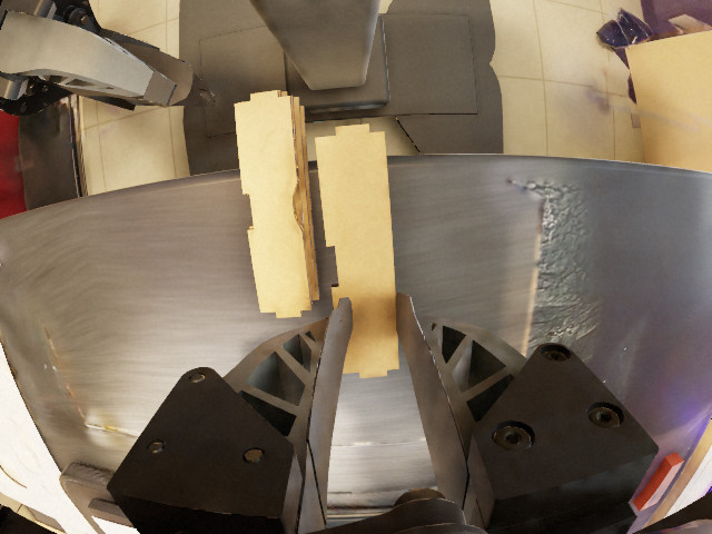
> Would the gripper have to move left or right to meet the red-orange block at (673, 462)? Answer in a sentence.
I'm going with right.
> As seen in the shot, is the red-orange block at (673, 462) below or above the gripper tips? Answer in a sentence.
In the shot, the red-orange block at (673, 462) is below the gripper tips.
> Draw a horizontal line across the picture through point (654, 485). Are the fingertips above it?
Yes.
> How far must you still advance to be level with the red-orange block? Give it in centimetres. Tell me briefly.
Looks like 2.8cm.
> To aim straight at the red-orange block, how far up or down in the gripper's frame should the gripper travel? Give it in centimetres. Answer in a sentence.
It's 19.2cm down.
